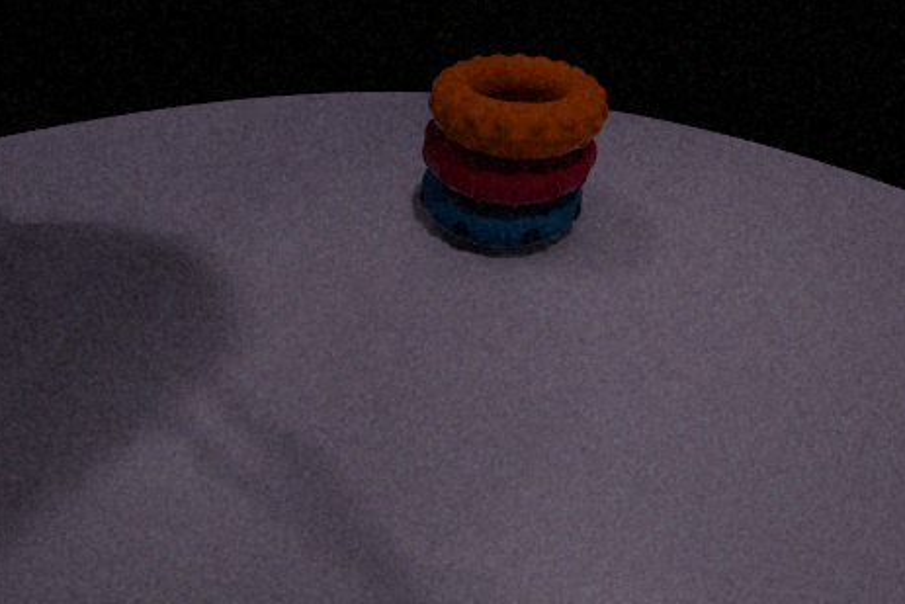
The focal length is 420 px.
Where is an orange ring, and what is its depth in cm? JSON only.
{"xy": [532, 92], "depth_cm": 22.5}
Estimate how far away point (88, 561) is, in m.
0.119
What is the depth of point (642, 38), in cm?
92.1
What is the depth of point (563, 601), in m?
0.118
